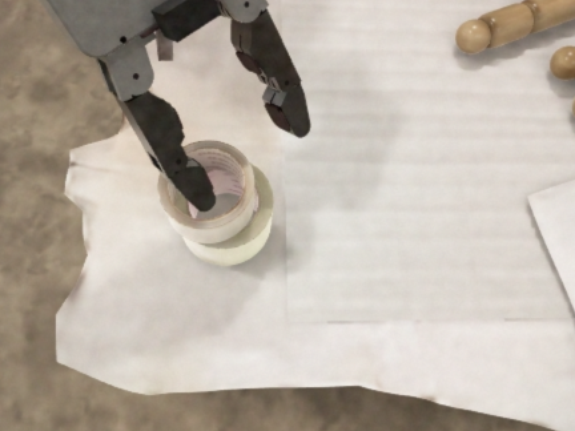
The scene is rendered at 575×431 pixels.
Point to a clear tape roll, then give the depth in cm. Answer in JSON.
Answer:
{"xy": [200, 149], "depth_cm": 51.2}

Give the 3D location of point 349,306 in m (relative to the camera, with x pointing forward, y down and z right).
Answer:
(0.594, 0.102, 0.070)

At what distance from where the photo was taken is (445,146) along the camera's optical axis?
0.667 metres

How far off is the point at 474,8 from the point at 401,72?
0.162 metres

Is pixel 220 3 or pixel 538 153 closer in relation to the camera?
pixel 220 3

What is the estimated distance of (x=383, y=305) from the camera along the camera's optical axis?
0.597 m

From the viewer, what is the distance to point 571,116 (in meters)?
0.694

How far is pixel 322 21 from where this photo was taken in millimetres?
716

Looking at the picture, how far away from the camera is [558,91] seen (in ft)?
2.316

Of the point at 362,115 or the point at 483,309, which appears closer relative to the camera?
the point at 483,309

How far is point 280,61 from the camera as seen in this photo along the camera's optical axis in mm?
457

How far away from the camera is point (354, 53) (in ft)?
2.306

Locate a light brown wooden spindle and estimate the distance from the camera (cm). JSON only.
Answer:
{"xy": [515, 20], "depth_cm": 68.2}

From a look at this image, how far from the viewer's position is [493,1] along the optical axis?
2.454 ft

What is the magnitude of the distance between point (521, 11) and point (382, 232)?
0.357 metres

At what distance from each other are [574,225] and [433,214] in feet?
0.556

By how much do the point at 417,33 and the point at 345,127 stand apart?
0.604 ft

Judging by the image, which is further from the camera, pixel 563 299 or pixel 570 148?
pixel 570 148

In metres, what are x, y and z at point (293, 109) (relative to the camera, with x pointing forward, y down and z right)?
(0.489, -0.099, 0.006)
